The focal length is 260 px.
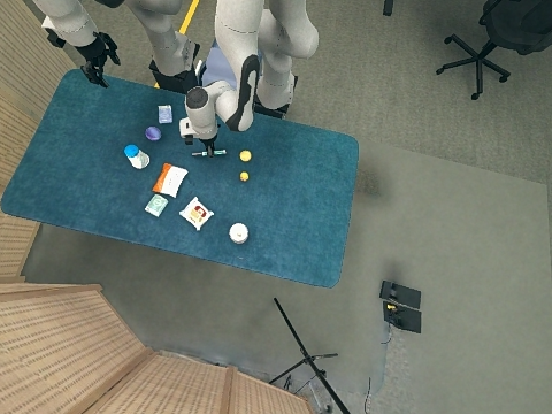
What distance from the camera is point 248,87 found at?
2.446ft

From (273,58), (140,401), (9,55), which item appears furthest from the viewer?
(9,55)

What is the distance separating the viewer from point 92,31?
2.247 feet

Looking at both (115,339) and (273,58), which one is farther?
(115,339)

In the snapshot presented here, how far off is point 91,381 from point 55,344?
0.664 ft

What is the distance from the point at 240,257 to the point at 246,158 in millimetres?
429

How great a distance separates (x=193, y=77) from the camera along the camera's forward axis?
4.406ft

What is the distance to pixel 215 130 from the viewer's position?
3.028ft

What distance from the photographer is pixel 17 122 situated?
4.687 feet

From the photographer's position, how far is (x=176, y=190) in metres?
1.075

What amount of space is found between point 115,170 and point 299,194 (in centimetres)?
78.1

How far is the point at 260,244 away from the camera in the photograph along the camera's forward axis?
107.6 centimetres

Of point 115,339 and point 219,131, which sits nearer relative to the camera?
point 219,131

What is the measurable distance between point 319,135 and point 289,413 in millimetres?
1368

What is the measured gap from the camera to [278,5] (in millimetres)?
748

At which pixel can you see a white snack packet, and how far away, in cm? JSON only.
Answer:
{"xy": [194, 213], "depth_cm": 104.7}

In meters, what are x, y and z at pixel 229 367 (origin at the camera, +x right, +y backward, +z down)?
(-0.284, -1.581, 0.964)

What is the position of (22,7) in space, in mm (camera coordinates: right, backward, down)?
(-1372, -1383, -1079)
